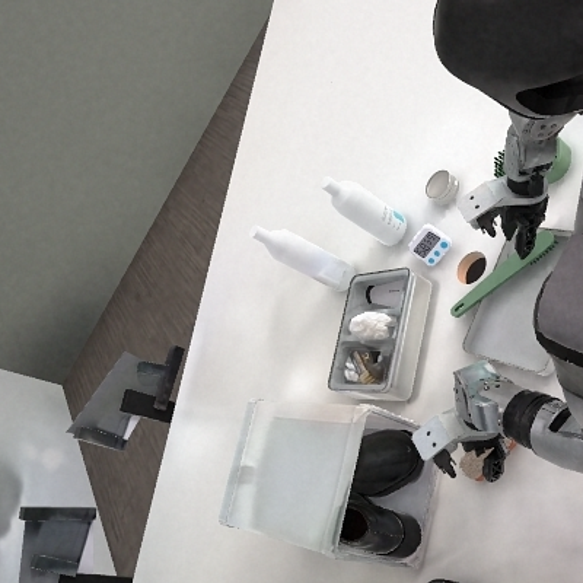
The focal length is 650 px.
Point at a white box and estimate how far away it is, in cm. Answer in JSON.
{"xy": [302, 443], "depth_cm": 97.0}
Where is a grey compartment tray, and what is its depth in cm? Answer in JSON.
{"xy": [402, 346], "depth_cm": 107.5}
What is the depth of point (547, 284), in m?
0.513
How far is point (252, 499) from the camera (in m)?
1.011
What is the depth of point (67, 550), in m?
1.643
